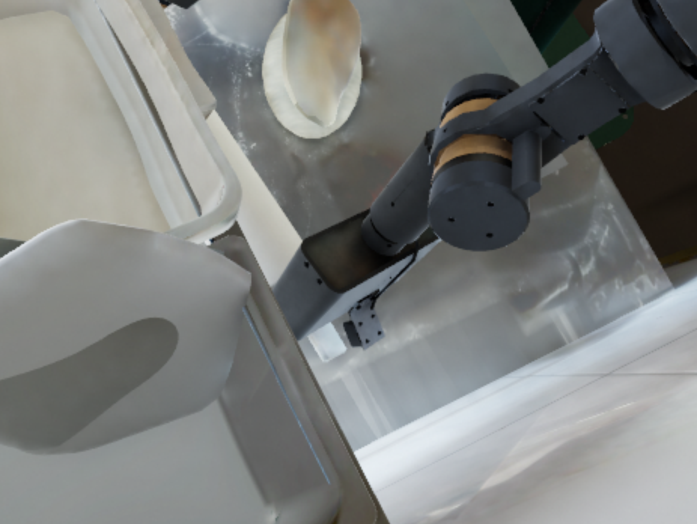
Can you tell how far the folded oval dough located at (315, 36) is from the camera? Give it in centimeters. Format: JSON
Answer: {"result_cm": 62.9}
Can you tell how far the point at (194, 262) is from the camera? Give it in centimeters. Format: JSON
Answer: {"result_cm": 25.3}
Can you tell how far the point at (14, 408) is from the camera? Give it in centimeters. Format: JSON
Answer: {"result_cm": 25.5}
